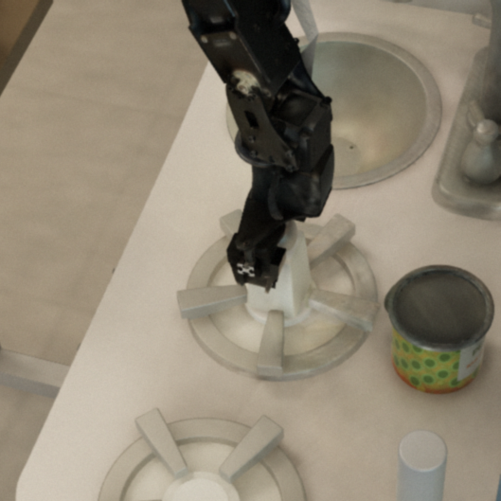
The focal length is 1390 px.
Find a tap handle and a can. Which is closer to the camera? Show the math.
Tap handle: pixel (477, 162), depth ≈ 97.0 cm
Can: pixel (446, 355), depth ≈ 86.8 cm
Depths: 86.8 < 97.0
Closer: can
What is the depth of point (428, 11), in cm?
111.5
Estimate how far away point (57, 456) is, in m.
0.910
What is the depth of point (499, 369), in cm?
90.9
